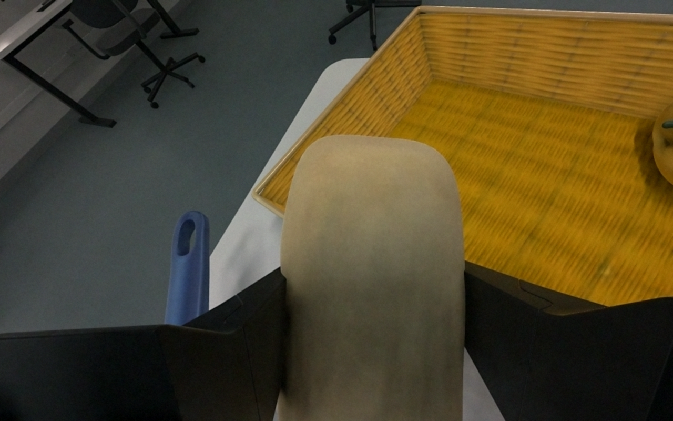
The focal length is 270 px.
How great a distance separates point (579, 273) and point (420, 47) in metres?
0.275

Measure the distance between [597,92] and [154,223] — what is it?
6.104 ft

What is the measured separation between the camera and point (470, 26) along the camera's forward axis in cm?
27.6

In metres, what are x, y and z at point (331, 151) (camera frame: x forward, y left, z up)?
(0.091, 0.002, 0.020)

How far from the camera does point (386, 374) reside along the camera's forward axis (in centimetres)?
7.1

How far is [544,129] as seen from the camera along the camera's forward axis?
249 millimetres

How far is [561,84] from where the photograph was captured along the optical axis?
25.0 cm

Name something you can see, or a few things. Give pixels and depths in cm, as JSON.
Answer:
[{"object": "bread", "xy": [346, 252], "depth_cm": 8.0}]

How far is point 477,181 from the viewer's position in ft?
0.804

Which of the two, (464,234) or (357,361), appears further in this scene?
(464,234)

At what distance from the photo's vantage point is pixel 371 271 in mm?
77

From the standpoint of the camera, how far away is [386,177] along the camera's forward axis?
0.281 ft

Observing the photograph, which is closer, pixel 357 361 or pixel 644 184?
pixel 357 361

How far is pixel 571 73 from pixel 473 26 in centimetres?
10.2

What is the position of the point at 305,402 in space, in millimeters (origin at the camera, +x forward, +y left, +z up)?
(73, 8, -52)

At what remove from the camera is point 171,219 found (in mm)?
1533

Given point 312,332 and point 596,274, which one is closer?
point 312,332

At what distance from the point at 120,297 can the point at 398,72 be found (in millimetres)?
1700
